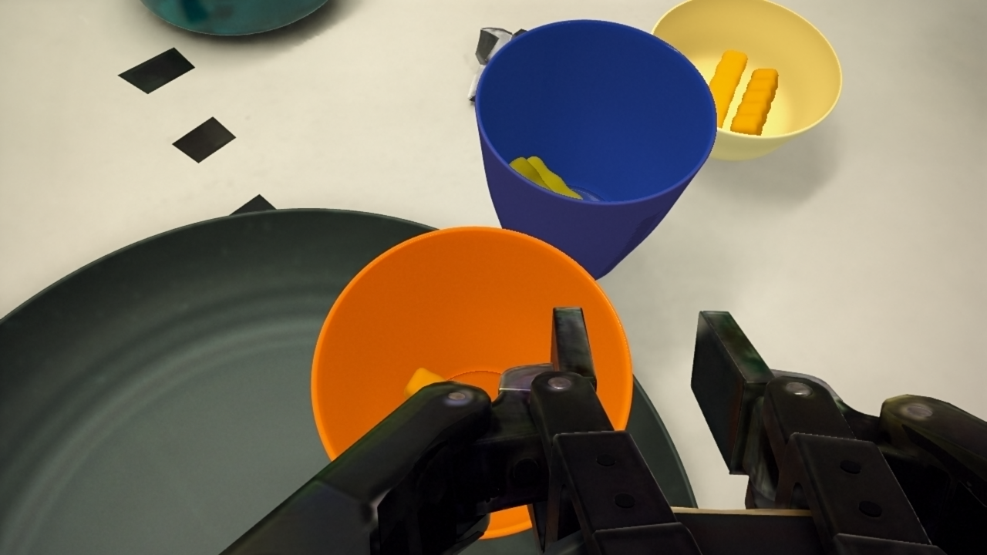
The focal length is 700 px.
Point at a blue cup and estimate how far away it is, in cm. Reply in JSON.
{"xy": [608, 103], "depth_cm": 27.0}
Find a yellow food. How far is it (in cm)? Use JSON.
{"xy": [760, 103], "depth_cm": 29.8}
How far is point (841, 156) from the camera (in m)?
0.321
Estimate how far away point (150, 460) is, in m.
0.237
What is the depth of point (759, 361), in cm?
14.3
